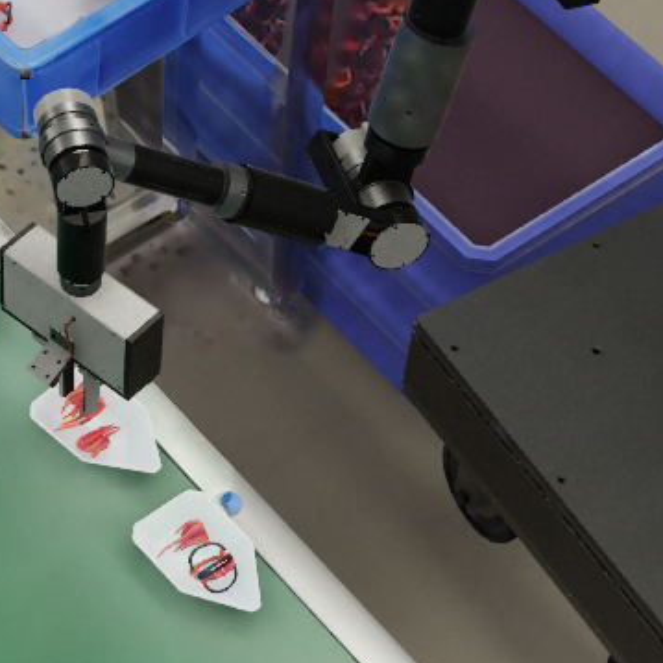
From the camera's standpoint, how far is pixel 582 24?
3196 mm

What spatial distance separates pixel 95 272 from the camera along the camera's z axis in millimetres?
2041

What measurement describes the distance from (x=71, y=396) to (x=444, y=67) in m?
0.453

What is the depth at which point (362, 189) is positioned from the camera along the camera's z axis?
7.268 ft

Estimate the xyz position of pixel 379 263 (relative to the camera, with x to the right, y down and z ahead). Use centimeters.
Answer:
(4.4, -6.2, 221.1)

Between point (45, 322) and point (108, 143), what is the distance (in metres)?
0.201

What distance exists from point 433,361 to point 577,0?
908mm

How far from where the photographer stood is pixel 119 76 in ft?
8.187

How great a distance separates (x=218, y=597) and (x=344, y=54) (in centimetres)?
122.2

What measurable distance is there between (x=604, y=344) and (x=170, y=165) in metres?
0.908

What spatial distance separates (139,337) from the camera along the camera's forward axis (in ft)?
6.715

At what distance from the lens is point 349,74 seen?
3.161 metres

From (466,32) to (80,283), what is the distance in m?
0.400

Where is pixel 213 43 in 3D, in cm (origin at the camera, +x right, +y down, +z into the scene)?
(-15.5, -37.7, 318.1)

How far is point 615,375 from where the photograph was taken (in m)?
2.784

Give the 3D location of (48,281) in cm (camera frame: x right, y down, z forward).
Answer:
(-24.2, -4.3, 207.3)

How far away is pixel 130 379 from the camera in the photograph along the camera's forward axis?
2.081m

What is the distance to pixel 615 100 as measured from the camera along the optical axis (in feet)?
10.421
